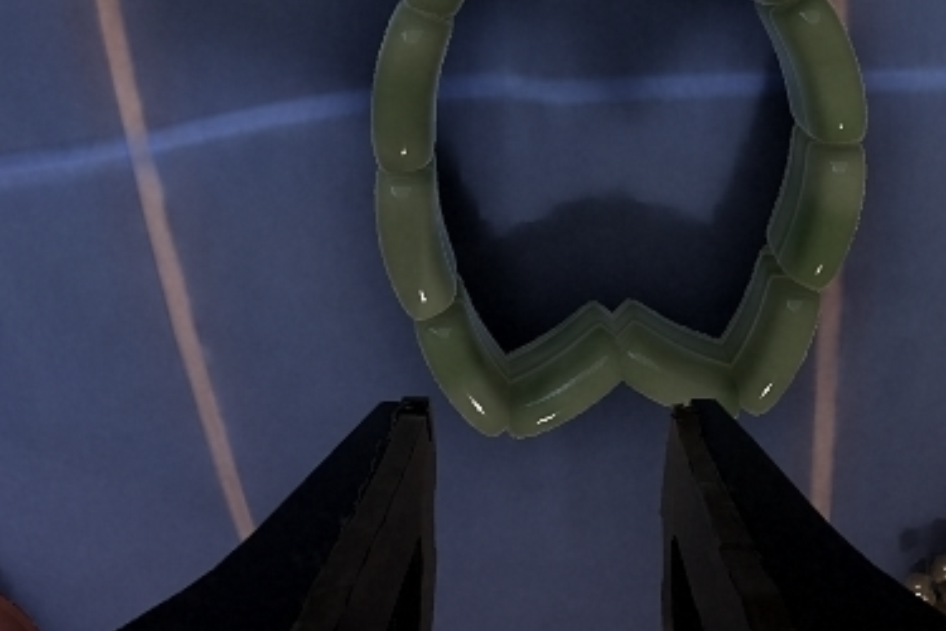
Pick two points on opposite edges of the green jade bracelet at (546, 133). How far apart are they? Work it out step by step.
Physical span ≈ 5.4 cm
Edges: (373, 143), (867, 115)
Span in pixels = √((867 − 373)² + (143 − 115)²) = 495 px
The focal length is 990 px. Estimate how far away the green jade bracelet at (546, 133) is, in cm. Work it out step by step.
Depth = focal length × physical span ÷ span in pixels = 990 × 5.4 ÷ 495 = 10.8 cm
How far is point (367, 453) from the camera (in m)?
0.08
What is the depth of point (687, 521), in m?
0.08
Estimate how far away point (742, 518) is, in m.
0.07
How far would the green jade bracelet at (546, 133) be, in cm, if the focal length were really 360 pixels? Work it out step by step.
Depth = focal length × physical span ÷ span in pixels = 360 × 5.4 ÷ 495 = 3.9 cm
